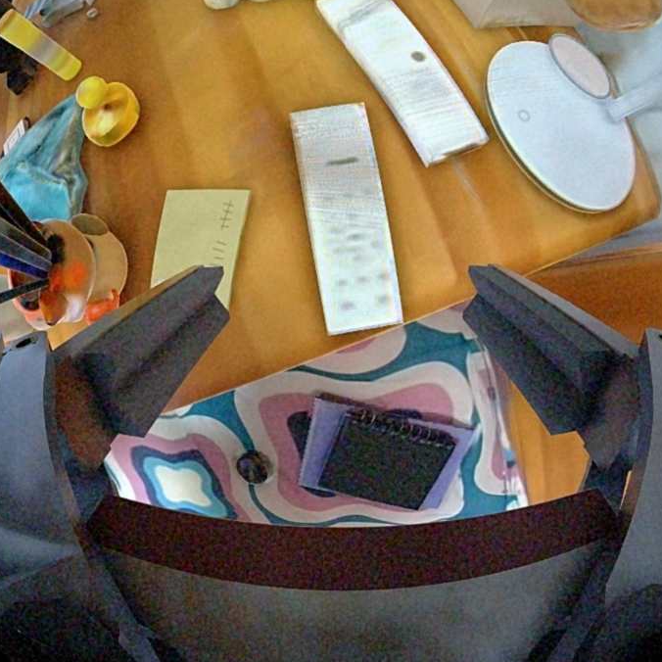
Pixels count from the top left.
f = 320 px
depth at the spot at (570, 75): 14 cm.
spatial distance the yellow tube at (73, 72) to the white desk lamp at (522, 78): 37 cm.
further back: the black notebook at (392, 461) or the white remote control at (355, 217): The black notebook.
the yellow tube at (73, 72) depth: 16 cm.
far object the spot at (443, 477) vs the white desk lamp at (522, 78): The spot at (443, 477).
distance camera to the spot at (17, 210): 8 cm.
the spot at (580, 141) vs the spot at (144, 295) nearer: The spot at (144, 295).
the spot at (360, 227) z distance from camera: 17 cm.
